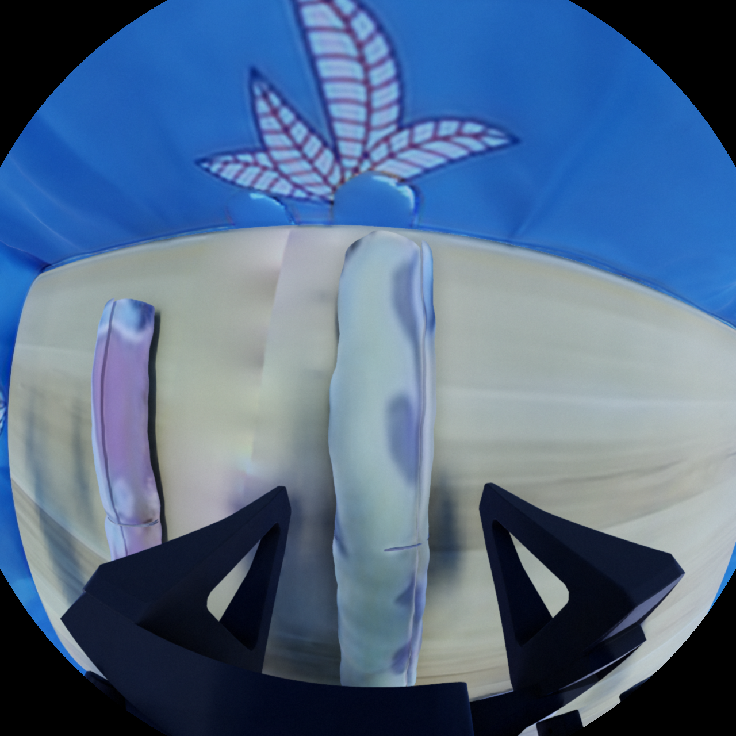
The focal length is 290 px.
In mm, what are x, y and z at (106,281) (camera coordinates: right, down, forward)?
(-221, -73, 165)

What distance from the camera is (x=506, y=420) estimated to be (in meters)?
0.143

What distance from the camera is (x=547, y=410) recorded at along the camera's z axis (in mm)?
143

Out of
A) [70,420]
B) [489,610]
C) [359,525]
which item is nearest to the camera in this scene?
[359,525]

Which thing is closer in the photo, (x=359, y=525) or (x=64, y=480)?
(x=359, y=525)

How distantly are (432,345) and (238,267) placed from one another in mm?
127

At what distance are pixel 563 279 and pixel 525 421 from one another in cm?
9.8

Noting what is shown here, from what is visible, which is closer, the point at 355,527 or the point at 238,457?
the point at 355,527

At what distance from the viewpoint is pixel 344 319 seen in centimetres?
12.1

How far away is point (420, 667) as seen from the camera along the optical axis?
11.8 centimetres

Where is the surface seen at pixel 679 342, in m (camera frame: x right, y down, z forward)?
(0.273, -0.022, 0.145)

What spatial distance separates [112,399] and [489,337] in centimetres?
21.6

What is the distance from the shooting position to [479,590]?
12.8 cm

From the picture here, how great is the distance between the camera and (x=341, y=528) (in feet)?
0.356

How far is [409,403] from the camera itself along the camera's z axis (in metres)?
0.111

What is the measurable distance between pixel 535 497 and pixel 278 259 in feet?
0.679

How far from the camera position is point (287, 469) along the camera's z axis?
0.467ft
